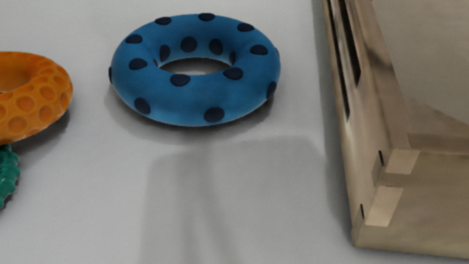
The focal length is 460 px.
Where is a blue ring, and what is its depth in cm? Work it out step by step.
Position in the image: (208, 105)
Opposite edges: (108, 69), (280, 69)
Apparent size = 280 - 108 = 172 px
Actual size ≈ 9.4 cm
Distance = focal length × actual size / apparent size = 460 × 9.4 / 172 = 25.1 cm
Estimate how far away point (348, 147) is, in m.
0.214
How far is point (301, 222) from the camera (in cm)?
19.8
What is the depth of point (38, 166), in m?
0.228
